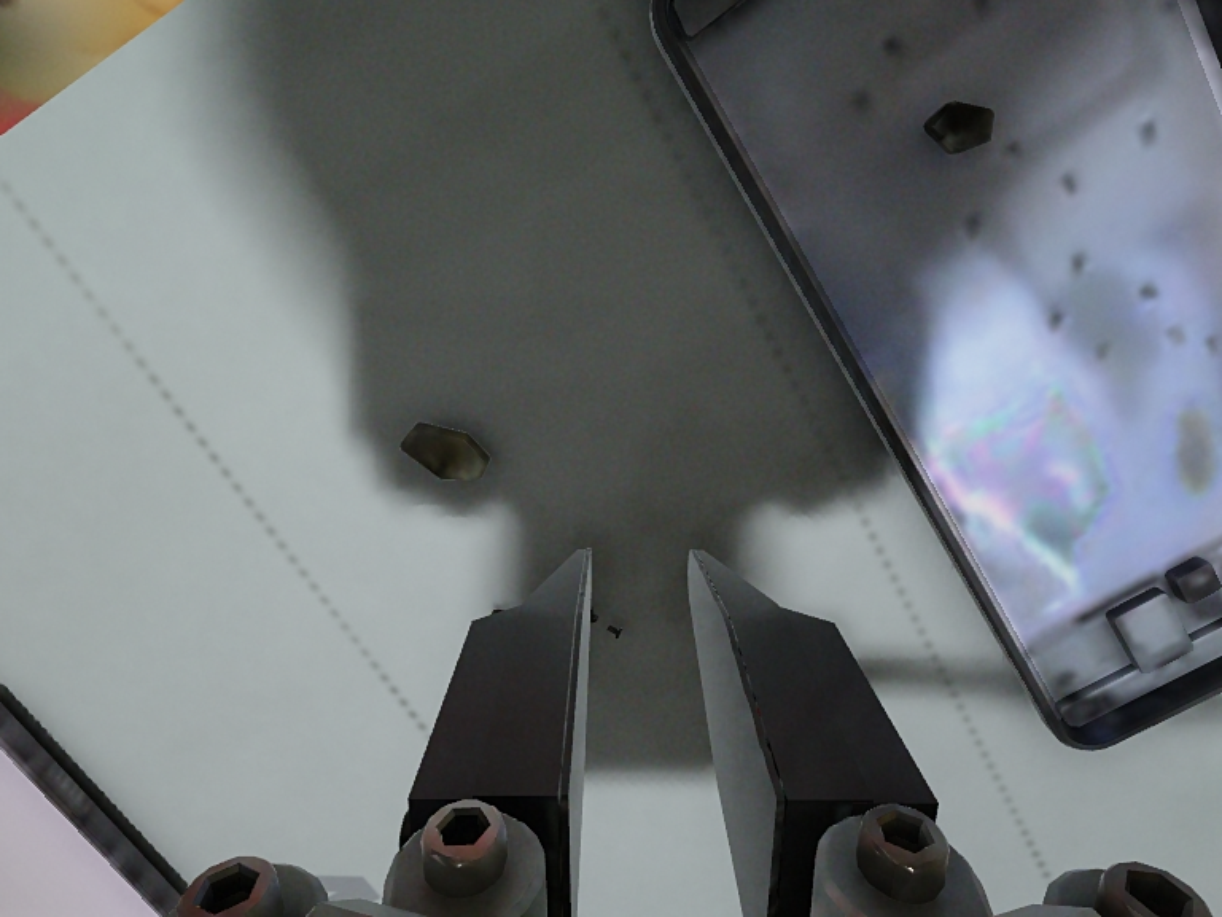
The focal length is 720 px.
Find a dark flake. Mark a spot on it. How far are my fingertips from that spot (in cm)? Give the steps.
Where the fingertips would meet: at (639, 565), depth ≈ 11.4 cm
Dark flake: at (436, 441), depth ≈ 12.5 cm
Forward = object depth - fingertip depth = 12.5 - 11.4 = 1.1 cm
Right of the fingertips ≈ -3.5 cm
Down from the fingertips ≈ -2.0 cm
Distance = sqrt(forward^2 + right^2 + down^2) = sqrt(1.1^2 + (-3.5)^2 + (-2.0)^2) = 4.2 cm
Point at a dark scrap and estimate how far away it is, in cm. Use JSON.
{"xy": [945, 126], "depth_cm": 10.8}
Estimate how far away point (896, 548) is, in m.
0.135
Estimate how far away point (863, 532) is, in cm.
13.4
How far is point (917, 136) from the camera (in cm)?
11.2
